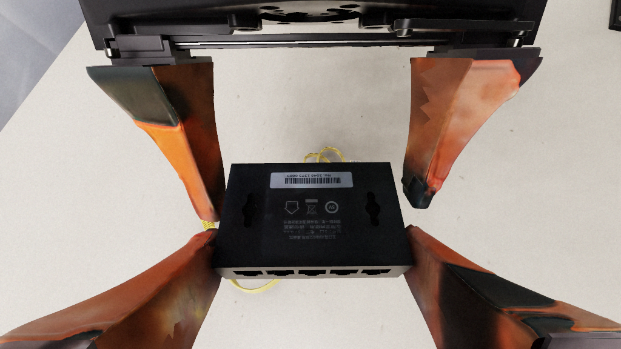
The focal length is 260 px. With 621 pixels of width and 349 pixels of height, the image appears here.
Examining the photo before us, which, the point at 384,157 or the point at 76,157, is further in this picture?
the point at 76,157

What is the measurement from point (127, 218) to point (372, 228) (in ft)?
0.886

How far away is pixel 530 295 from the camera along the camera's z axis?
0.222 feet

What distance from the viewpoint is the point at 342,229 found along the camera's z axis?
11.2cm

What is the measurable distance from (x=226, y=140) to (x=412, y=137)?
0.217 metres

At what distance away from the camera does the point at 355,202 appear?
0.119m

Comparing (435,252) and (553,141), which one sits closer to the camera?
(435,252)

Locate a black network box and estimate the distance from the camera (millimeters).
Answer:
[345, 237], 110 millimeters

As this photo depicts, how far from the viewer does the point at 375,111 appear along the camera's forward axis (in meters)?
0.282

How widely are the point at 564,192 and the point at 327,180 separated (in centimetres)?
24.9

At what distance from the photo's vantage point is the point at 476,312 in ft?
0.224

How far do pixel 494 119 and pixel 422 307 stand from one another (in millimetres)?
245

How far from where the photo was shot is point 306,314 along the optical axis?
8.69 inches

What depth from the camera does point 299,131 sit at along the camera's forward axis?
283 mm

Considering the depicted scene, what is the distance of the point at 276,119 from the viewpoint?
29.1 cm

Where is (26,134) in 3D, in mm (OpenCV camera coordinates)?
(-356, -51, 320)

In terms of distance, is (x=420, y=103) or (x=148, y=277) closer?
(x=148, y=277)

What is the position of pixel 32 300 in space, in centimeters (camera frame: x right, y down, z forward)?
(-27.0, 12.2, 24.8)

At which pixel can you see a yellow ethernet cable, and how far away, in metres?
(261, 288), 0.201 metres
